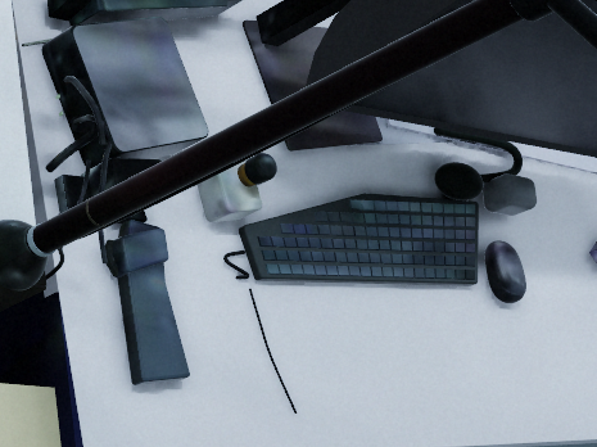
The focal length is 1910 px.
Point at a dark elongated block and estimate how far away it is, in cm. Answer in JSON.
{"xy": [136, 247], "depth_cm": 197.9}
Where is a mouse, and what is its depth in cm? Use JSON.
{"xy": [502, 269], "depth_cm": 237.2}
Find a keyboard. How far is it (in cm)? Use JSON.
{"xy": [428, 233], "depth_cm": 231.5}
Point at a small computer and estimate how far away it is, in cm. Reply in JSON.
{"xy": [140, 63], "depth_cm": 202.1}
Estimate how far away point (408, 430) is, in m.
2.21
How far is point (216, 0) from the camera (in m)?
2.12
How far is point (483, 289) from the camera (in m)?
2.38
